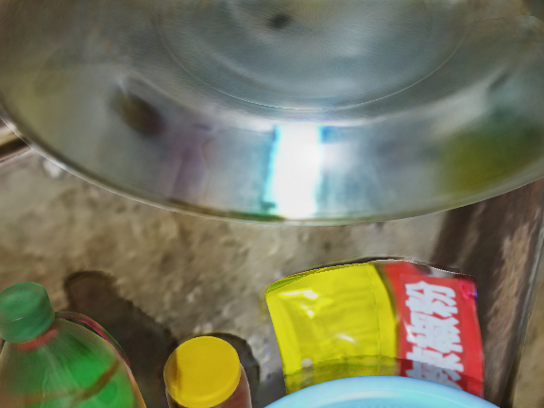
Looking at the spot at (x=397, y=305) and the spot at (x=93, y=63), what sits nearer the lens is the spot at (x=93, y=63).
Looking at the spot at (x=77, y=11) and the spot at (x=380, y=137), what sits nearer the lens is the spot at (x=77, y=11).
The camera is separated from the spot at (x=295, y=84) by 42.0 cm.
